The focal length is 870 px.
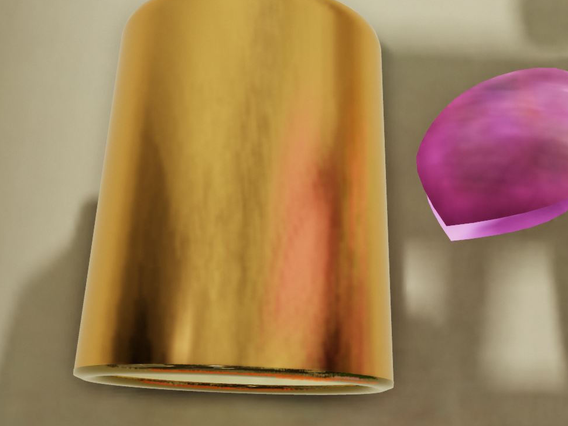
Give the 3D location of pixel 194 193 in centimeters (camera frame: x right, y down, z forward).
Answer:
(-1.3, -0.3, 12.7)

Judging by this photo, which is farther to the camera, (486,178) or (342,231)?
(342,231)

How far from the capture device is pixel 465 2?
193 millimetres

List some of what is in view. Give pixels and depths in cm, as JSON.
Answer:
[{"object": "gold candle", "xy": [229, 110], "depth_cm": 13.0}]

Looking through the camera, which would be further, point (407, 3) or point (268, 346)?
point (407, 3)

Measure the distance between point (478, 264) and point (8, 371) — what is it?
9.6 centimetres

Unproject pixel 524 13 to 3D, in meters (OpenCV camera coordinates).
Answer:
(0.055, -0.045, 0.194)

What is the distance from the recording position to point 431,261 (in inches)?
7.08

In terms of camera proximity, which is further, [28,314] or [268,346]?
[28,314]

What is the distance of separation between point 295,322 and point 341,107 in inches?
1.40

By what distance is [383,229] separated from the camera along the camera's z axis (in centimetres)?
14.1

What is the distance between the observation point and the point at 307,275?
12.5 centimetres

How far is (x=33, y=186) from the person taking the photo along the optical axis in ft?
0.564

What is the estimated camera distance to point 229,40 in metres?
0.133

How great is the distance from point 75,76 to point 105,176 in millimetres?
45

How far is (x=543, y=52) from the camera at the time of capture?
7.60 inches

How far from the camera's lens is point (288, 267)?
0.408ft

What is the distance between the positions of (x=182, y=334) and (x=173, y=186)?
22 mm
